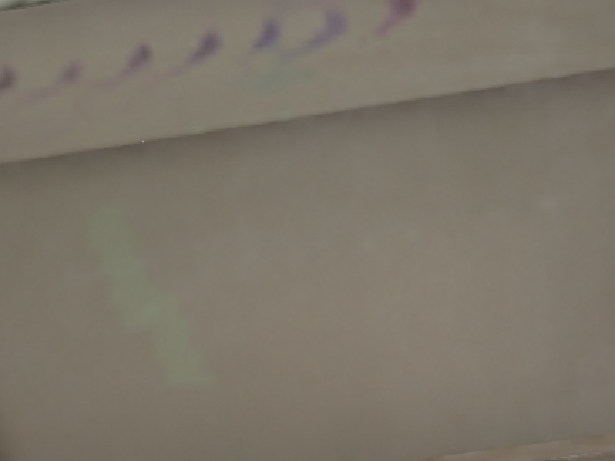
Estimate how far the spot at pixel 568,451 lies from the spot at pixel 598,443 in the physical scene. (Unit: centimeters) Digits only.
1.6
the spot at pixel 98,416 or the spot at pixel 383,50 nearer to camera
spot at pixel 383,50
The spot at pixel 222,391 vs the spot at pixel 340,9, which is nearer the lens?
spot at pixel 340,9
